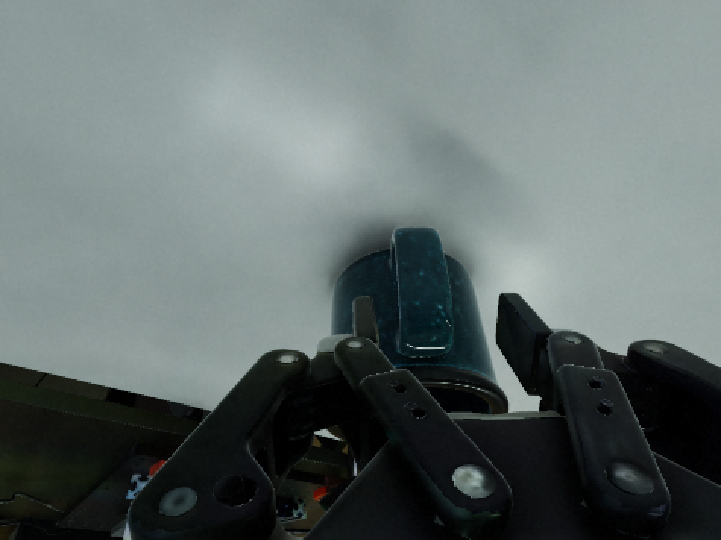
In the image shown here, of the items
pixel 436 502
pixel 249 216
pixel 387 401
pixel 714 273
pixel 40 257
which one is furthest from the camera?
pixel 714 273

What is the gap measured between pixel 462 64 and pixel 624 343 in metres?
0.297

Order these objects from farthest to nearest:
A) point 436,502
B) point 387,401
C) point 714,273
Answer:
1. point 714,273
2. point 387,401
3. point 436,502

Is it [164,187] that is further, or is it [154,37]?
[164,187]

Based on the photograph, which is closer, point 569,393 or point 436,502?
point 436,502

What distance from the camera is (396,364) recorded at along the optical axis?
21.7 centimetres

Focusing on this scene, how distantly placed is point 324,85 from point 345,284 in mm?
120

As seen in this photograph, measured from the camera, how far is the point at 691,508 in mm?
74

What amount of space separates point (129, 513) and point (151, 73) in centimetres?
17.5

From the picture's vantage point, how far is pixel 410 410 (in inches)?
3.51

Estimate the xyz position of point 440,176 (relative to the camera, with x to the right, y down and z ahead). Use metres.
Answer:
(0.042, -0.049, 0.231)

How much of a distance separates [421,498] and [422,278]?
135mm

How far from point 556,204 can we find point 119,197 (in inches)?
9.49

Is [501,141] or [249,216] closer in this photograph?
[501,141]

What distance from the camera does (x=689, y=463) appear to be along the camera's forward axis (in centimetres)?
11.0

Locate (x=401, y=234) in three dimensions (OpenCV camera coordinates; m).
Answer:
(0.021, -0.018, 0.228)

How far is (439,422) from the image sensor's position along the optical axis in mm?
85

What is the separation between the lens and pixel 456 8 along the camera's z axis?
0.552 ft

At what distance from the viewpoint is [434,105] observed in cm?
19.9

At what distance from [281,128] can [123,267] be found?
0.153 m

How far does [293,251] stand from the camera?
10.78 inches

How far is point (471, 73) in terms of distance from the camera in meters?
0.188

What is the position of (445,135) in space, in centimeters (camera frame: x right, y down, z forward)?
(4.1, -6.5, 21.2)
